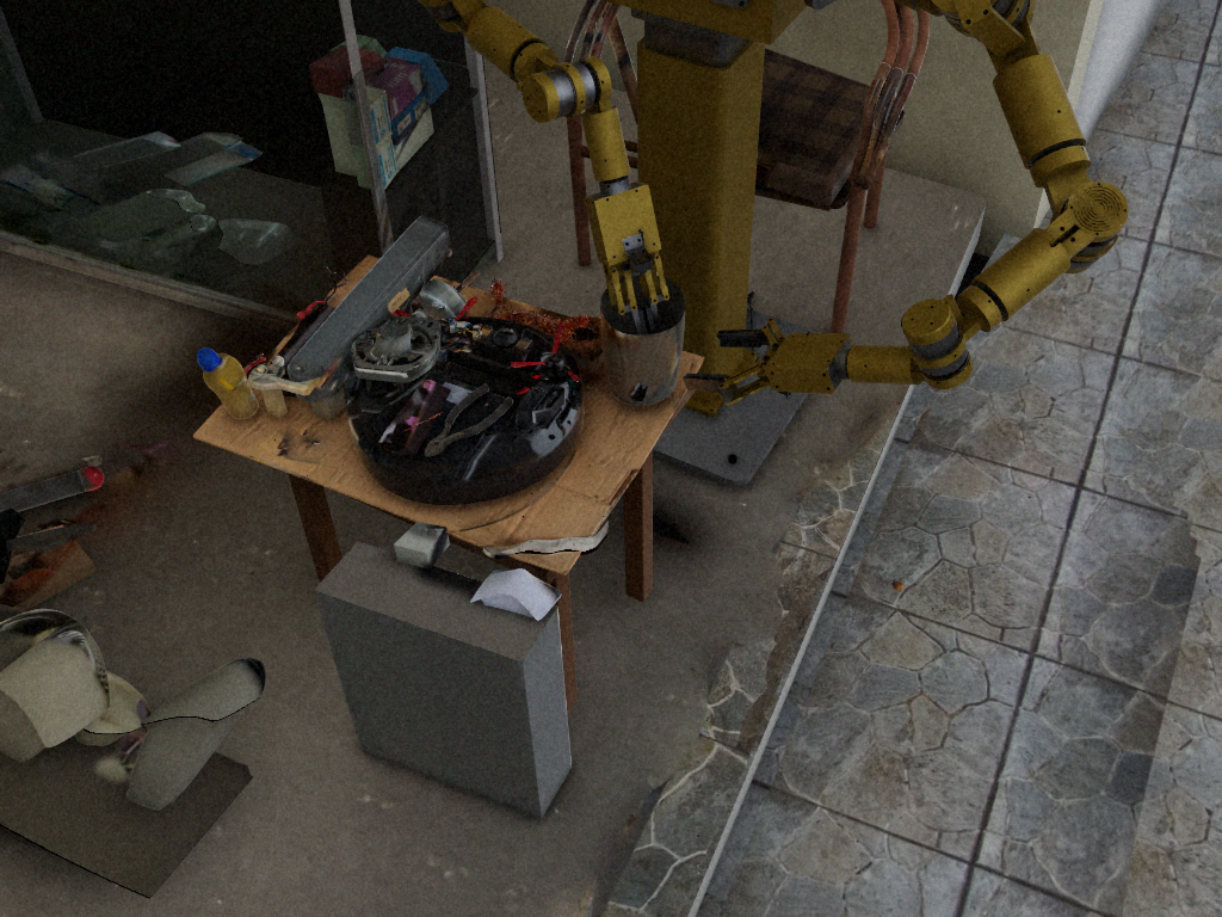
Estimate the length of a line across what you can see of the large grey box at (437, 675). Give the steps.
True size ≈ 35.9 cm
Endpoints: (328, 640), (567, 718)
Size in the image = sqrt((567 - 328)^2 + (718 - 640)^2) = 251 px
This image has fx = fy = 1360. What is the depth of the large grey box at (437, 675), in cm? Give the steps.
Depth = focal length * true size / size in the image = 1360 * 35.9 / 251 = 194.5 cm
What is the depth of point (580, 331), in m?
2.084
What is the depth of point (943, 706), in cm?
225.8
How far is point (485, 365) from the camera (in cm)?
199.4
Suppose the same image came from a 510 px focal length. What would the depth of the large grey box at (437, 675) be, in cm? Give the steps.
Depth = focal length * true size / size in the image = 510 * 35.9 / 251 = 72.9 cm
